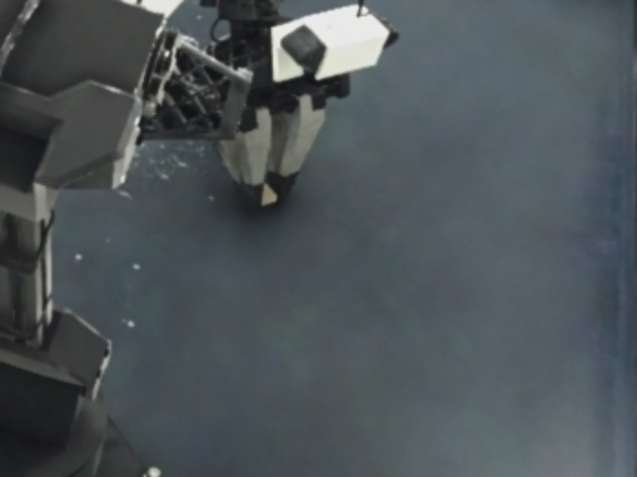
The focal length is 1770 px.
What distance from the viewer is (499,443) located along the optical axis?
4.068 ft

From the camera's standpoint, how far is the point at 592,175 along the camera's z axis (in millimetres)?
1514

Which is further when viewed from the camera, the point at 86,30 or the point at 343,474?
the point at 343,474

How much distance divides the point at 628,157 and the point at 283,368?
45.9 centimetres

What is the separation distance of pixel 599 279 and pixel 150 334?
38.5cm

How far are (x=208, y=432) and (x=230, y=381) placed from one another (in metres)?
0.052

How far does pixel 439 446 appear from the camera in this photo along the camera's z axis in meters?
1.221

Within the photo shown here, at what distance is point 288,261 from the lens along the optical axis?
1.324 metres

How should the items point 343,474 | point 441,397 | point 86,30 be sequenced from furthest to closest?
point 441,397
point 343,474
point 86,30

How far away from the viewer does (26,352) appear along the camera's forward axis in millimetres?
897

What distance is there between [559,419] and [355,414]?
6.10 inches

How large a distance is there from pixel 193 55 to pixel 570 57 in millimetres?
641

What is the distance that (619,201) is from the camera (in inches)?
58.93

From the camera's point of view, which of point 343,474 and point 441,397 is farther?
point 441,397

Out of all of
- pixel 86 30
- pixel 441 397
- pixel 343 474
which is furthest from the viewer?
pixel 441 397

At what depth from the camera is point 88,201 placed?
131.4cm

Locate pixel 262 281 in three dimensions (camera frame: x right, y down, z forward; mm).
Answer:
(-41, 31, 1300)

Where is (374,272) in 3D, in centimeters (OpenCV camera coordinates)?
(4.2, 2.5, 134.1)

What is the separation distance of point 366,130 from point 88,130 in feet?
2.711

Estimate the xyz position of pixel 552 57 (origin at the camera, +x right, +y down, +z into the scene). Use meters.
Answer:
(0.216, -0.167, 1.641)

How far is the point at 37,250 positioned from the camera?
29.42 inches

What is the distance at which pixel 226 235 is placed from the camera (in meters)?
1.327

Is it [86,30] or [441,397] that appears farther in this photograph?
[441,397]
